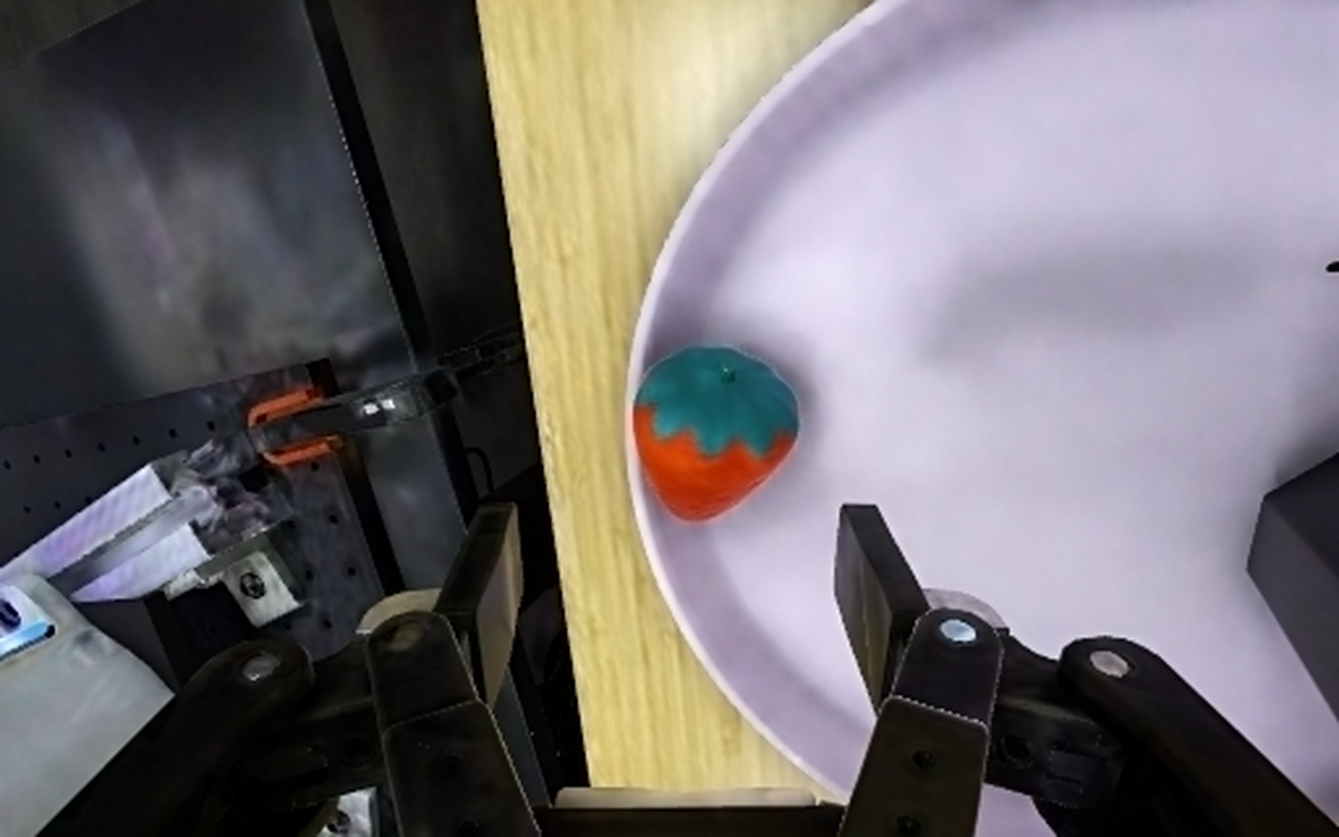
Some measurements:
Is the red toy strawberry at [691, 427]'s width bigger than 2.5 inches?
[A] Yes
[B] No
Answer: B
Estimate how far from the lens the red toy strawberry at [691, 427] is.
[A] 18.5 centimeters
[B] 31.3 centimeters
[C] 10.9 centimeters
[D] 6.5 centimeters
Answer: A
